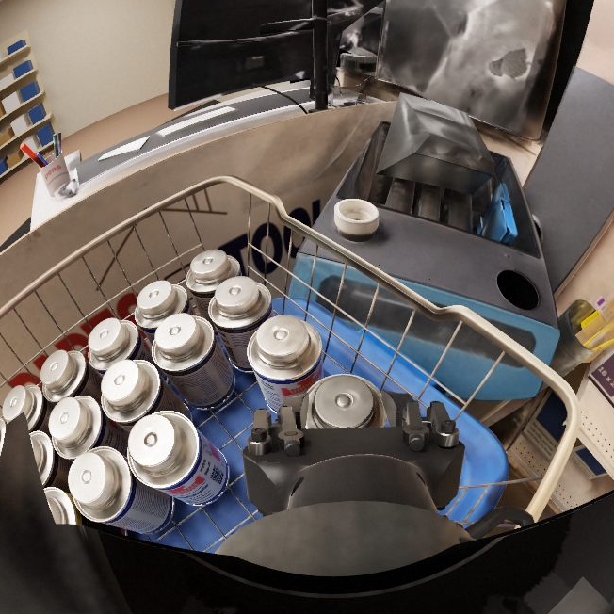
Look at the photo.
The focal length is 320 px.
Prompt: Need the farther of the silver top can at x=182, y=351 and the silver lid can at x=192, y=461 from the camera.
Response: The more distant is the silver top can.

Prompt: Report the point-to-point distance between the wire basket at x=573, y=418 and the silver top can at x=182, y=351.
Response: Close to 12.0 inches.

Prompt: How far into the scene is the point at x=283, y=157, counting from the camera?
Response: The camera is 34.2 inches from the point at x=283, y=157.

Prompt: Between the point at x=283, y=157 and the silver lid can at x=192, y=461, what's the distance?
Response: About 34.0 inches.

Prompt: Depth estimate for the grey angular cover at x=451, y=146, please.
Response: About 20.4 inches.

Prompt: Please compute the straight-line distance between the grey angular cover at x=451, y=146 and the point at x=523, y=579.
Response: It's about 26.1 inches.

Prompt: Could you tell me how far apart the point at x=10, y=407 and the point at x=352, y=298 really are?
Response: It's about 18.7 inches.

